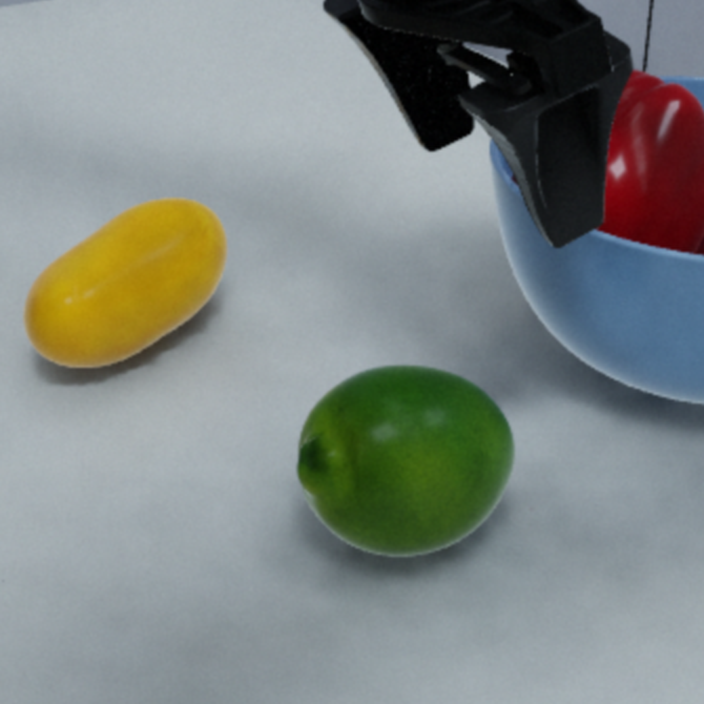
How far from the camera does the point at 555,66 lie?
46.2cm

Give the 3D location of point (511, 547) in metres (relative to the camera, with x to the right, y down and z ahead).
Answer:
(0.059, 0.072, 0.575)

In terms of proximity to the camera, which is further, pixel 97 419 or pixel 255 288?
pixel 255 288

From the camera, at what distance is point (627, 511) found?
59.4cm

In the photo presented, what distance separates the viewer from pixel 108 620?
539mm

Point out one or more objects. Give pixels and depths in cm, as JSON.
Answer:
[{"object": "yellow mango", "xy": [78, 291], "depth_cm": 63.5}, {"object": "green lime", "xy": [433, 429], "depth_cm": 53.3}]

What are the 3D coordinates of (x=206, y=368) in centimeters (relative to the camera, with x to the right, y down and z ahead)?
(-6.3, 0.7, 68.3)

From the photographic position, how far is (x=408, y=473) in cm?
52.9

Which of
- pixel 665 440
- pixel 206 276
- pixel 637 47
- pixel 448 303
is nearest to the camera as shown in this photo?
pixel 665 440

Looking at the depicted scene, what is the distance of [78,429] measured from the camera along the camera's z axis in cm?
64.1

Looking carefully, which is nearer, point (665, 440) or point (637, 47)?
point (665, 440)

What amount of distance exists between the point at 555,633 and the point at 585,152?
16.5cm

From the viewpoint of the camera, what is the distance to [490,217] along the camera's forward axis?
0.82 m

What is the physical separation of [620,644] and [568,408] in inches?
5.87

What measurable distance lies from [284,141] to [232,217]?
0.11 metres

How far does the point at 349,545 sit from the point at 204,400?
0.383ft

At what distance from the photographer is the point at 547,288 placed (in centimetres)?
61.8

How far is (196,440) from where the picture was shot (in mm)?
635
